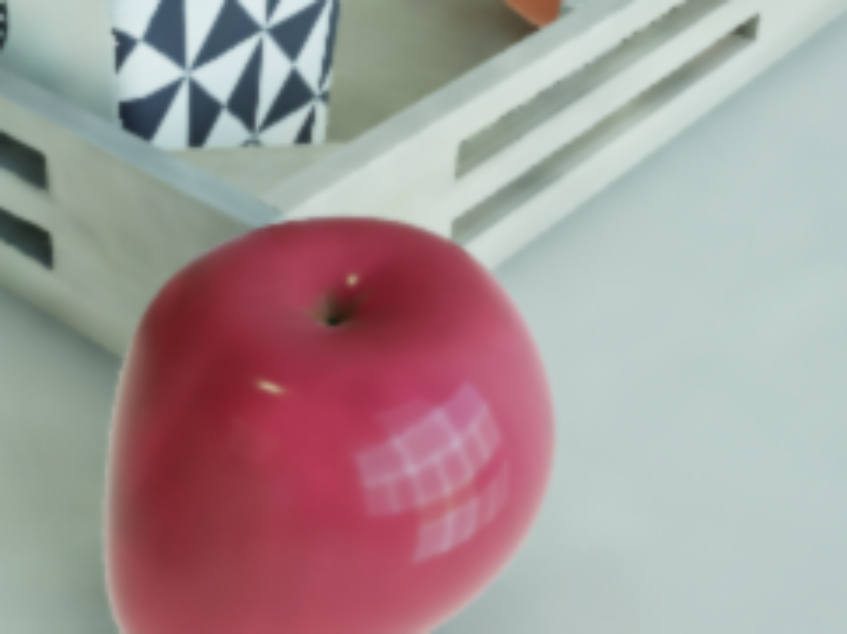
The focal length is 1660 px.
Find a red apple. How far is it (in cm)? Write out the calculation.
Position in the image: (267, 457)
Opposite edges: (112, 425), (555, 425)
Size in the image = 555 - 112 = 443 px
Physical size: about 7.1 cm
Distance from the camera = focal length * physical size / size in the image = 1660 * 7.1 / 443 = 26.6 cm
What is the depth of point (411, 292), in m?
0.27
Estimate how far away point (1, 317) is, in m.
0.39
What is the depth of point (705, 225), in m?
0.43
